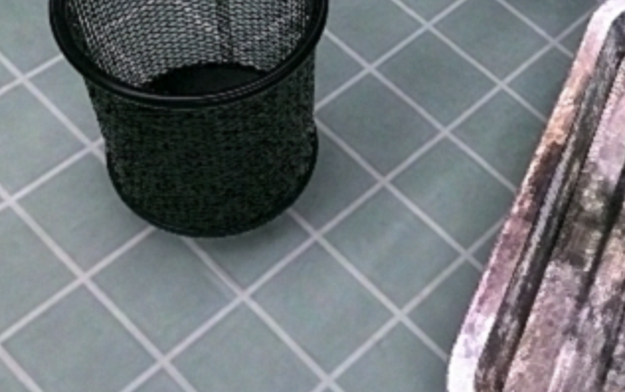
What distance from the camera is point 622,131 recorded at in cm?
45.1

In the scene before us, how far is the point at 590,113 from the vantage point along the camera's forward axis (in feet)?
1.465

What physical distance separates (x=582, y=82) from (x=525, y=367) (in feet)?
0.438

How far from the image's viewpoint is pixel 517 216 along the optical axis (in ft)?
1.338

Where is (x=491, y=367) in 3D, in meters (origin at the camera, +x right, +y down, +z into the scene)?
(0.067, 0.064, 0.383)

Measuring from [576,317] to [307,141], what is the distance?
12.8cm

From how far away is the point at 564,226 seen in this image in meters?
0.425

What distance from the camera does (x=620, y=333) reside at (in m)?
0.399

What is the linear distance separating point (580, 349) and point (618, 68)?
5.78 inches

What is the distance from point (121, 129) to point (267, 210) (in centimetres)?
7.3

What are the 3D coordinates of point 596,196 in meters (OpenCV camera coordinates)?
(0.123, 0.001, 0.432)

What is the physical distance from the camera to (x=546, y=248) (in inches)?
16.34

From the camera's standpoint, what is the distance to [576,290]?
0.409 meters

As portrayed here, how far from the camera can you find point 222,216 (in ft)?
1.308
